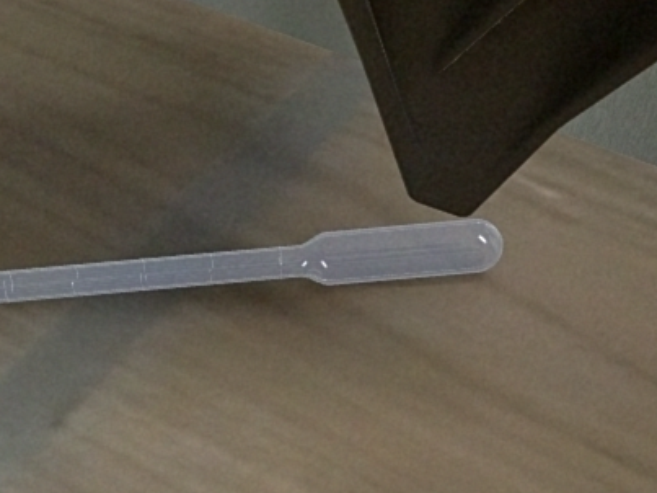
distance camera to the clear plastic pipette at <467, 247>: 11.4 inches
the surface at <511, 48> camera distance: 8.6 inches
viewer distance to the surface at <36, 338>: 11.4 inches
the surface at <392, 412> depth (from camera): 10.7 inches
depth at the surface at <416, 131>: 9.1 inches
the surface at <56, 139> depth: 13.3 inches
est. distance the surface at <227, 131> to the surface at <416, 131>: 4.5 inches
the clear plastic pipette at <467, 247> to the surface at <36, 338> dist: 3.7 inches
